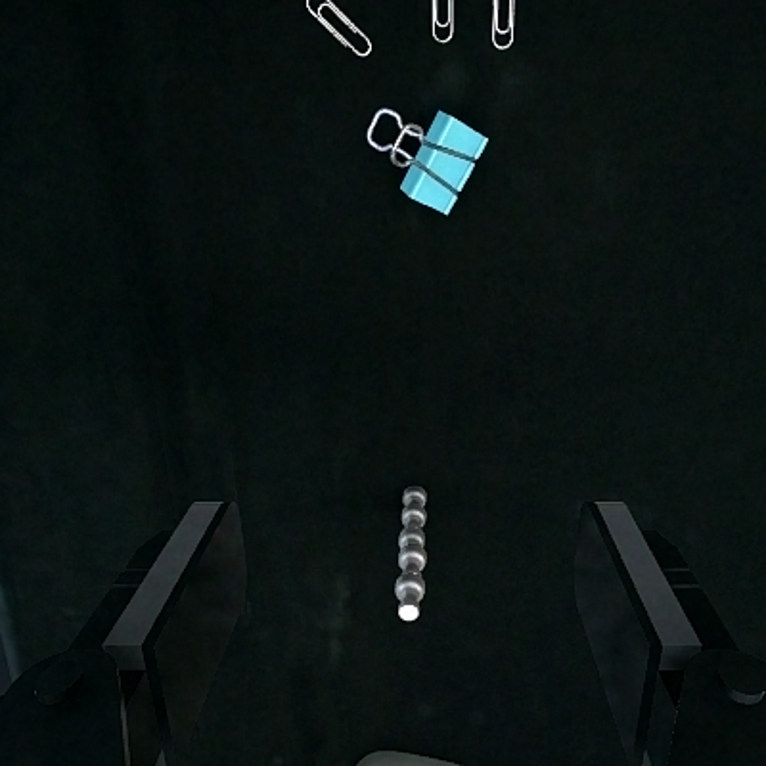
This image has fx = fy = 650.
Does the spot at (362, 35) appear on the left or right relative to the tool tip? left
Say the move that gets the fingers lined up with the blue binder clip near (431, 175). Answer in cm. right by 0.5 cm; up by 5.6 cm
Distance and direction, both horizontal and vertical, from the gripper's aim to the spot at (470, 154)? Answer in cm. right by 1.9 cm; up by 6.3 cm
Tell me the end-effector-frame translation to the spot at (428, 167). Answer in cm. right by 0.3 cm; up by 5.9 cm; forward by 14.7 cm
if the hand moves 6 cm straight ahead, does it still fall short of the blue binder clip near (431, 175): yes
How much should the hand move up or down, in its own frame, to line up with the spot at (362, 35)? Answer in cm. up by 10.3 cm
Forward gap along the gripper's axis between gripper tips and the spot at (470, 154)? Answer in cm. 15.8 cm
